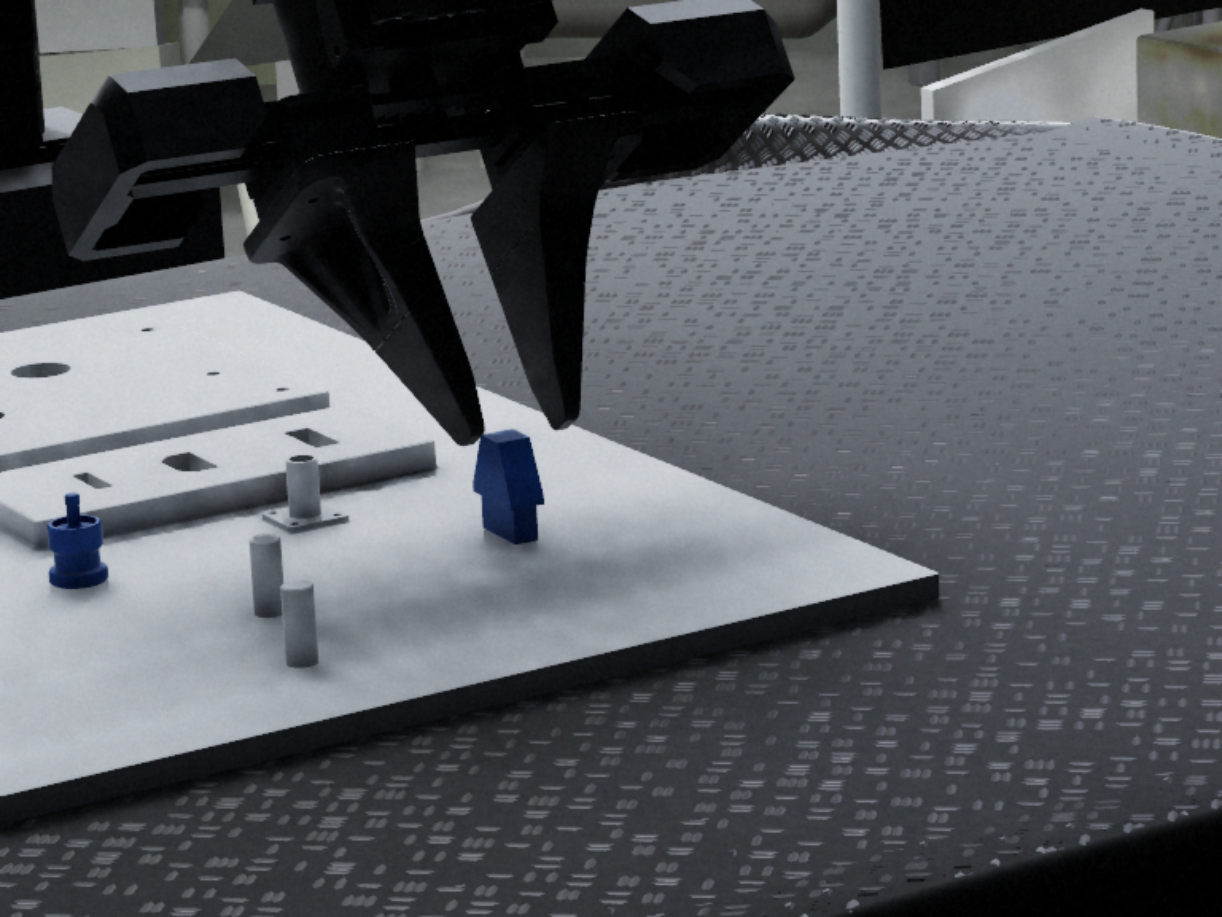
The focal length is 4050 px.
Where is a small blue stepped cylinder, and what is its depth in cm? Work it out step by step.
Pixel: (81, 545)
Opposite edges: (75, 492), (78, 588)
Size in pixels = √((78 − 75)² + (588 − 492)²) = 96 px
Real size ≈ 2.4 cm
Depth = focal length × real size ÷ size in pixels = 4050 × 2.4 ÷ 96 = 101.2 cm
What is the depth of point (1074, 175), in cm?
143.5
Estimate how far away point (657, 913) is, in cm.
79.8
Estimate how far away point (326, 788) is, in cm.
87.5
